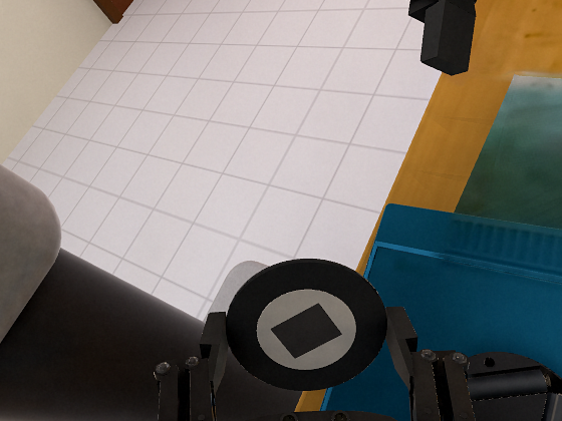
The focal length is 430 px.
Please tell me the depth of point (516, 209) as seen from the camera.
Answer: approximately 274mm
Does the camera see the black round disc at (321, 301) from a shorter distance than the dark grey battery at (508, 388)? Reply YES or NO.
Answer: YES
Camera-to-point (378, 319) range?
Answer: approximately 175mm
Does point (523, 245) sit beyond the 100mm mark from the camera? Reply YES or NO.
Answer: YES
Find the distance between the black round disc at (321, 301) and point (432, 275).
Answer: approximately 129mm
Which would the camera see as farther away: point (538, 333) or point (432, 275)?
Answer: point (432, 275)
